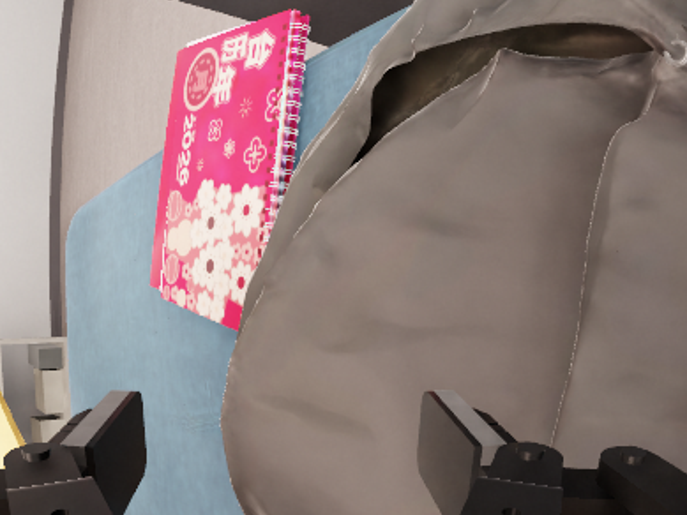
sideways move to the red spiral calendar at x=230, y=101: Left by 0.033 m.
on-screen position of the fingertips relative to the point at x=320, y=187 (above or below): Below.
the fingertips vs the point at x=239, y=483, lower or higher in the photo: Higher.
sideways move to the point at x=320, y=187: Right by 0.020 m.
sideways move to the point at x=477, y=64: Right by 0.088 m.
